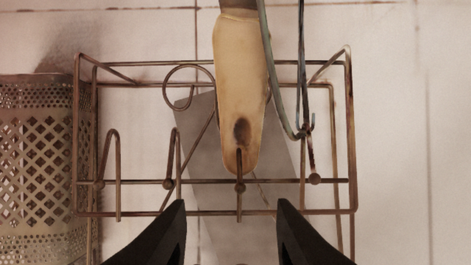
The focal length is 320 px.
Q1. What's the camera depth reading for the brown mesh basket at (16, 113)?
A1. Around 9.2 in

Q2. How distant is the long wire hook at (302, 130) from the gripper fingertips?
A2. Around 3.1 in

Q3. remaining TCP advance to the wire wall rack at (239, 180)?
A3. Around 1.7 in

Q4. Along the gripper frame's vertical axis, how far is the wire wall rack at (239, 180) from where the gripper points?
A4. 0.7 in down

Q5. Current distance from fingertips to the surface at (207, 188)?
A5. Around 6.3 in

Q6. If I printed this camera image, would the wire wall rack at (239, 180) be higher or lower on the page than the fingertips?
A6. Higher

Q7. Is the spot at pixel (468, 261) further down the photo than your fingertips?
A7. Yes

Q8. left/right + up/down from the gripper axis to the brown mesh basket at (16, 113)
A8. 6.2 in left and 0.8 in down

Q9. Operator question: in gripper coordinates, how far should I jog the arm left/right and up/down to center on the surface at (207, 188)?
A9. 0.9 in left and 3.7 in down

